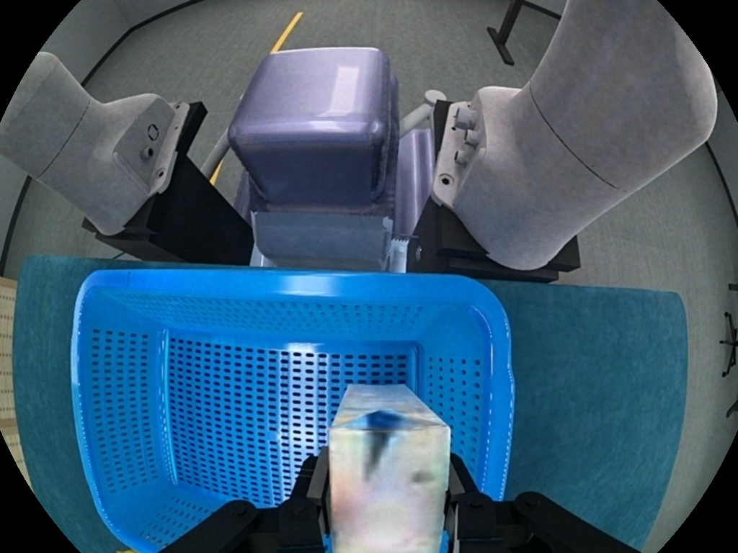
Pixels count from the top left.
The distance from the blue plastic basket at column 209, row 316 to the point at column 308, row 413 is 12 cm.
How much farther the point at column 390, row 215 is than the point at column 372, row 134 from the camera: 17 cm.
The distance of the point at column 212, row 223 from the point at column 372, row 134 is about 32 cm.
